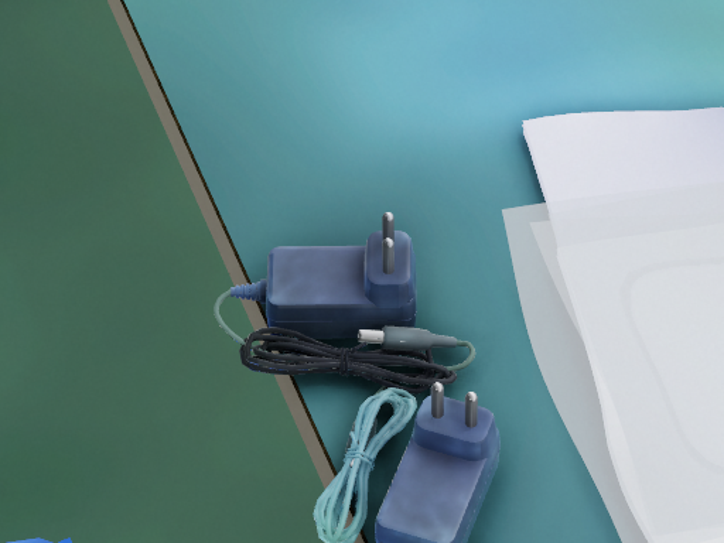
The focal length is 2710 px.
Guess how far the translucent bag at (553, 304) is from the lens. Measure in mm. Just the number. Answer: 1128
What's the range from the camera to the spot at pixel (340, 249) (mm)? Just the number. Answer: 1140
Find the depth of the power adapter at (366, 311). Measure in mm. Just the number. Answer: 1124
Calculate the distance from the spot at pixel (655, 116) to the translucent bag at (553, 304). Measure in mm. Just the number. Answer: 124
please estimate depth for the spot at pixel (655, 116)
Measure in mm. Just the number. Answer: 1205
